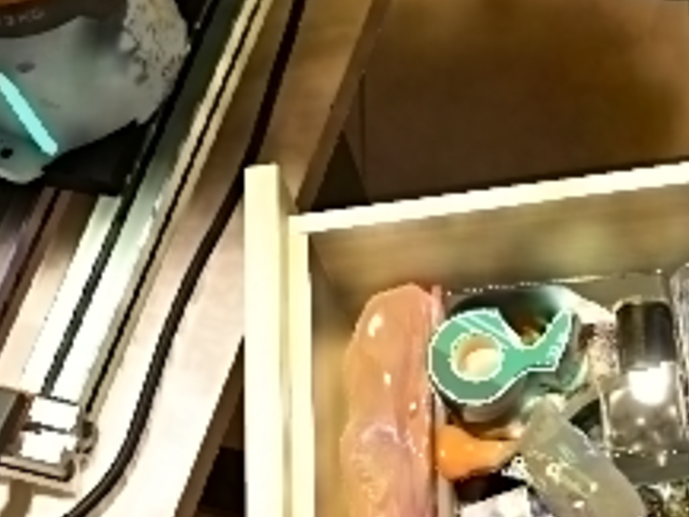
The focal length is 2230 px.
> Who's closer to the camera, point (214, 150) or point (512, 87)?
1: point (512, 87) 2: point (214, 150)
2
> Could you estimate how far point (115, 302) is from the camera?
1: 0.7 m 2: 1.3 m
2
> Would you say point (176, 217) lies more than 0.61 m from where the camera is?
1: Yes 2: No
1
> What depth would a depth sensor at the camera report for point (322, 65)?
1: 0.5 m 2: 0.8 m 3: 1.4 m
3
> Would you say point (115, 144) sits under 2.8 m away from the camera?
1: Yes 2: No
1
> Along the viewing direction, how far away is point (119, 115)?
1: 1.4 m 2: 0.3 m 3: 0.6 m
1
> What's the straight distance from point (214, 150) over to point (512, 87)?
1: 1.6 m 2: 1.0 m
2
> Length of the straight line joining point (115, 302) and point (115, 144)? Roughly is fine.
0.1 m
